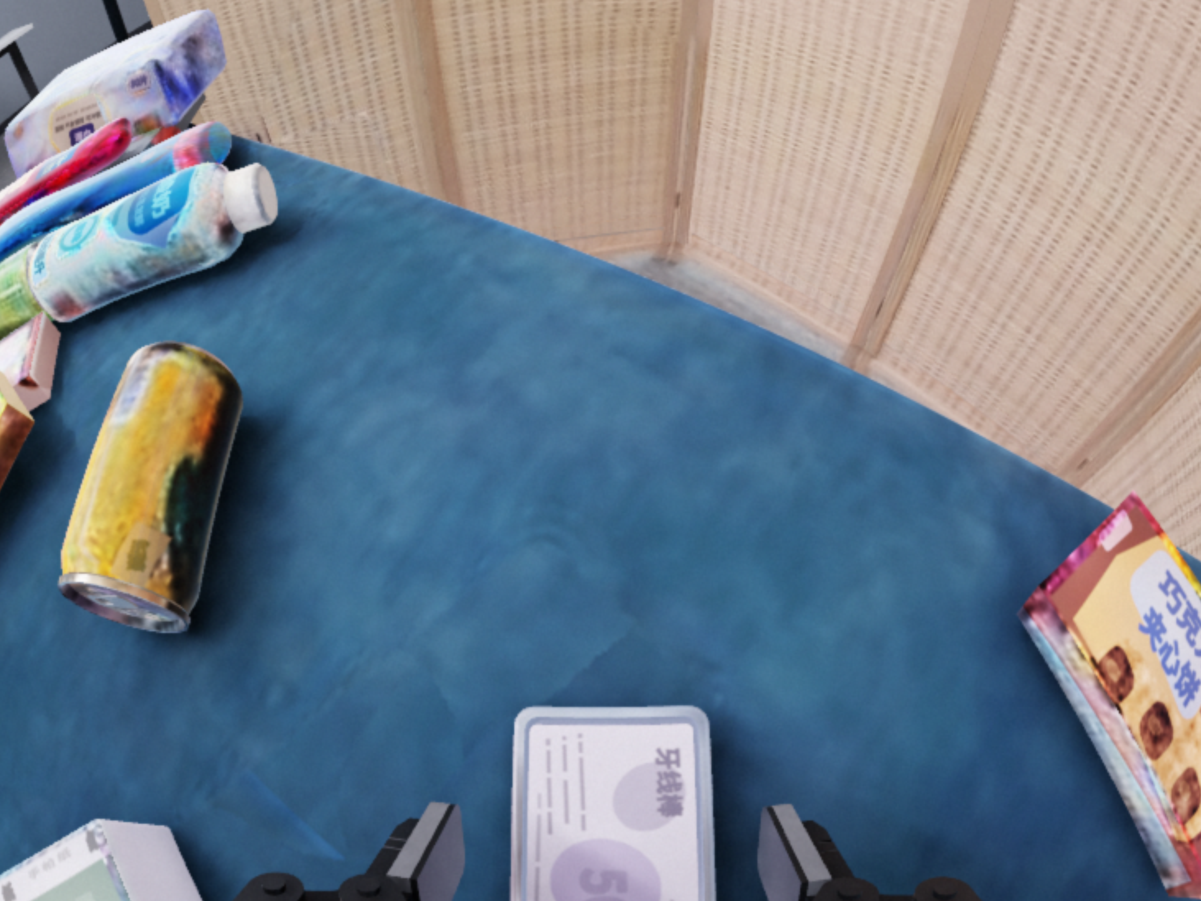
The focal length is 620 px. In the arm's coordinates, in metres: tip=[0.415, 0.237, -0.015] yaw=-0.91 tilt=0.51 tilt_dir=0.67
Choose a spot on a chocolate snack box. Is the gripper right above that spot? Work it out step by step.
Chocolate snack box: at (1106, 660)
Spot straight below the gripper: (611, 832)
Offset right in the image ≈ 0.163 m
Offset up in the image ≈ 0.033 m
Image right, in the arm's axes = (cos(yaw), sin(yaw)) = (cos(-0.91), sin(-0.91)) = (0.614, -0.790)
Image up, in the arm's axes = (-sin(yaw), cos(yaw)) = (0.790, 0.614)
Move = offset right × image right + offset up × image up = 0.163 × (0.614, -0.790) + 0.033 × (0.790, 0.614) = (0.126, -0.109) m
Target = tip + move = (0.415, 0.237) + (0.126, -0.109) = (0.541, 0.128) m
Length of the move = √(0.126² + (-0.109)²) = 0.167 m
Lined up (within 0.02 m)? 0.167 ≥ 0.02, so no
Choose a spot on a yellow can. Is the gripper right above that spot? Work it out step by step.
Yellow can: at (161, 398)
Spot straight below the gripper: (611, 832)
Offset right in the image ≈ -0.174 m
Offset up in the image ≈ 0.129 m
Image right, in the arm's axes = (cos(yaw), sin(yaw)) = (cos(-0.91), sin(-0.91)) = (0.614, -0.790)
Image up, in the arm's axes = (-sin(yaw), cos(yaw)) = (0.790, 0.614)
Move = offset right × image right + offset up × image up = -0.174 × (0.614, -0.790) + 0.129 × (0.790, 0.614) = (-0.005, 0.217) m
Target = tip + move = (0.415, 0.237) + (-0.005, 0.217) = (0.410, 0.454) m
Length of the move = √((-0.005)² + 0.217²) = 0.217 m
Lined up (within 0.02 m)? 0.217 ≥ 0.02, so no
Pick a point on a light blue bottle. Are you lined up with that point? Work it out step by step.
Light blue bottle: at (132, 242)
Spot straight below the gripper: (611, 832)
Offset right in the image ≈ -0.282 m
Offset up in the image ≈ 0.255 m
Image right, in the arm's axes = (cos(yaw), sin(yaw)) = (cos(-0.91), sin(-0.91)) = (0.614, -0.790)
Image up, in the arm's axes = (-sin(yaw), cos(yaw)) = (0.790, 0.614)
Move = offset right × image right + offset up × image up = -0.282 × (0.614, -0.790) + 0.255 × (0.790, 0.614) = (0.028, 0.379) m
Target = tip + move = (0.415, 0.237) + (0.028, 0.379) = (0.443, 0.616) m
Length of the move = √(0.028² + 0.379²) = 0.380 m
Lined up (within 0.02 m)? 0.380 ≥ 0.02, so no
